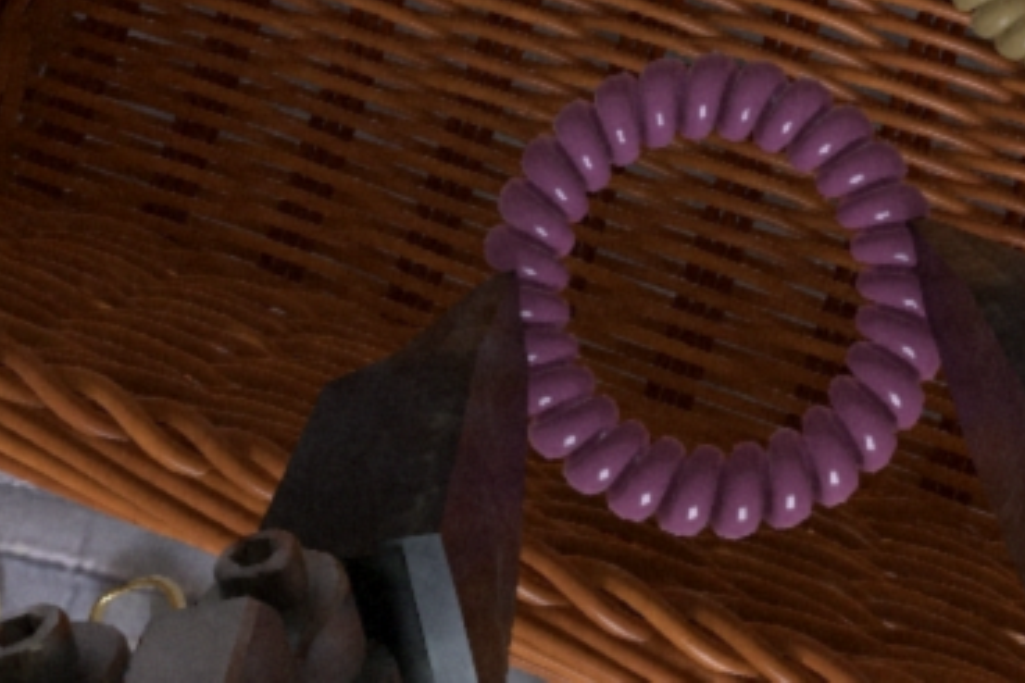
Q1. What's the actual width across the purple coil hair tie located at (584, 137)? Round it.
A1. Approx. 2 in.

